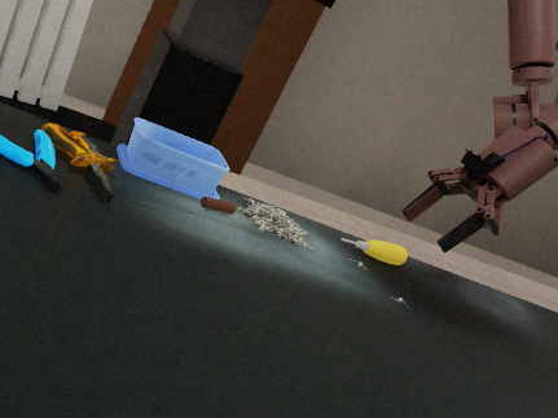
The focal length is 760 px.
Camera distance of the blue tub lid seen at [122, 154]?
82.7 cm or so.

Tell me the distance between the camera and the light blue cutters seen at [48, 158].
70.3 cm or so.

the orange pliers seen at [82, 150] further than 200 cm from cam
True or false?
False

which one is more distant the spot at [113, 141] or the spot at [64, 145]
The spot at [113, 141] sits farther back.

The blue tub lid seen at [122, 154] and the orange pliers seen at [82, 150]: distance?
It's about 8.6 cm.

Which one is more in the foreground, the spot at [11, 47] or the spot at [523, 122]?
The spot at [523, 122] is nearer.

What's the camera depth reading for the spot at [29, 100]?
211.9 cm from the camera.

